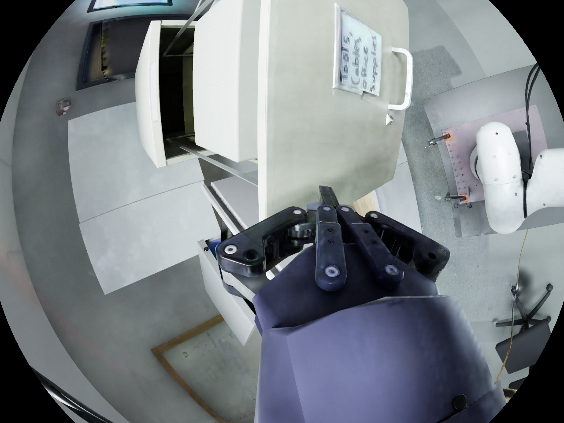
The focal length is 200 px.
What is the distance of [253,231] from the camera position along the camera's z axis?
0.10 metres

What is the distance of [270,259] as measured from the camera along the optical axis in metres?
0.11

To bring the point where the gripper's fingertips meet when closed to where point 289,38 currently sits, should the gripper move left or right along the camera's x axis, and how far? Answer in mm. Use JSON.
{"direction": "left", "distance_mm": 29}

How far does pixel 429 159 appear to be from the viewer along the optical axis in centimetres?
125.6

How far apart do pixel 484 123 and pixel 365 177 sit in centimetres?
71.3

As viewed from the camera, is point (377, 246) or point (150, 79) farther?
point (150, 79)

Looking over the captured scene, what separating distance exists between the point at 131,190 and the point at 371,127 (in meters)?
1.08

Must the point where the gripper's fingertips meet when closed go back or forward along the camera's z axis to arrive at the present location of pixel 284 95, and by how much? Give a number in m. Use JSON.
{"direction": "back", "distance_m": 0.049}

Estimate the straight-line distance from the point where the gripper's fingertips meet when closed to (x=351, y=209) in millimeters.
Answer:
47

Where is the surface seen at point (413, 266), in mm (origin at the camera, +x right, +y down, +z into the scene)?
(71, 30, 92)

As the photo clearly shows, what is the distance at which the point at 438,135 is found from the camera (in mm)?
607

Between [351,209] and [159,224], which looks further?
[159,224]

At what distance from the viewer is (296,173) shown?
0.518 feet

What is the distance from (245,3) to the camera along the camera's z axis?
0.18 meters

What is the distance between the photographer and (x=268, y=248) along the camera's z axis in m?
0.11

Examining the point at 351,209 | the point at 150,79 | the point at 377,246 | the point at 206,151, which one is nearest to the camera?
the point at 377,246

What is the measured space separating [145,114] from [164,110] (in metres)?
0.57

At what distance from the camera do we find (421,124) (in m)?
1.21

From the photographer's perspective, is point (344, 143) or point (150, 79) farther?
point (150, 79)

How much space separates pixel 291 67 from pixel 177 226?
1.04m

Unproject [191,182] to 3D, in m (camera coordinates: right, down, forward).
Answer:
(-0.504, -0.163, 1.051)

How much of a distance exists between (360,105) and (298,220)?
0.15m

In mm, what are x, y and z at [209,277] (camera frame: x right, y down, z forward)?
(-310, 282, 798)

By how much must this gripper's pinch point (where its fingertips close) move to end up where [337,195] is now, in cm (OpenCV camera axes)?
(2.7, -0.5, 4.9)

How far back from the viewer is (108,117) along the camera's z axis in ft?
2.51

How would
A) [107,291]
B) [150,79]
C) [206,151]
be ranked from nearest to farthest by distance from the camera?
[150,79]
[206,151]
[107,291]

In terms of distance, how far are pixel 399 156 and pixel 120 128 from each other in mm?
1758
